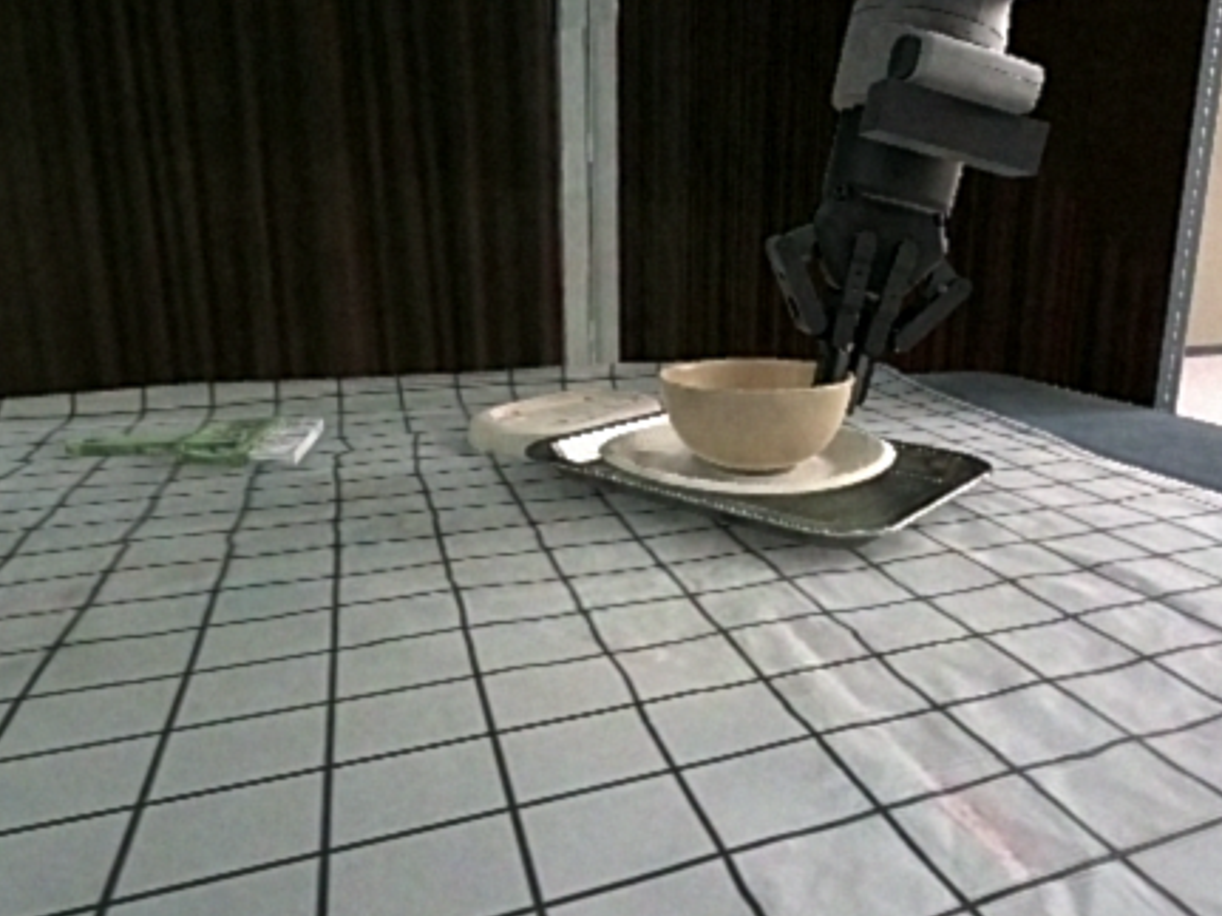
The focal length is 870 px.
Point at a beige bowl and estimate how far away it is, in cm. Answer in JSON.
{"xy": [798, 418], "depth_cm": 47.0}
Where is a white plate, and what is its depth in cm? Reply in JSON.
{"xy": [662, 455], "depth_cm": 56.0}
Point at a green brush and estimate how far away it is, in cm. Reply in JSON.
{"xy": [301, 435], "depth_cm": 60.1}
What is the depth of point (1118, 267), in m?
0.915
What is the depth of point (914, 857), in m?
0.222
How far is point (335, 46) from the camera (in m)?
0.720
